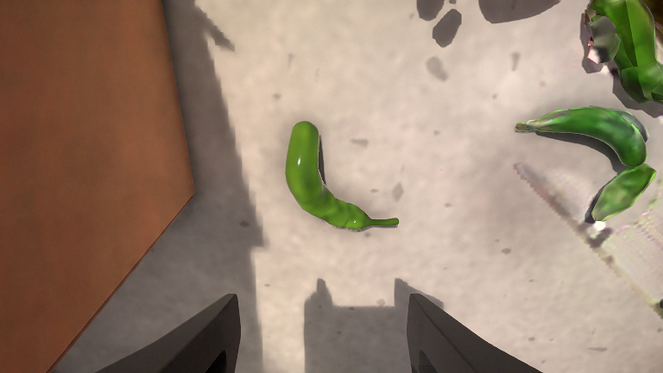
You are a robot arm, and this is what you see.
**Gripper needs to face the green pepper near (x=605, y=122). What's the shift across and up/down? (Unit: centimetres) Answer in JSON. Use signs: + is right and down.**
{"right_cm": 14.2, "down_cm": -3.0}

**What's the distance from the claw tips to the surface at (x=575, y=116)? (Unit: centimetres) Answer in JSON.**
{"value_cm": 17.1}

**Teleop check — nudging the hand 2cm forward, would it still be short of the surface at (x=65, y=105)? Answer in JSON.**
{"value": true}

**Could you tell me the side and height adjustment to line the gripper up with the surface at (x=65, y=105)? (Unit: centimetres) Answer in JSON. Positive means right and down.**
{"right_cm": -8.0, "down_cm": -5.1}

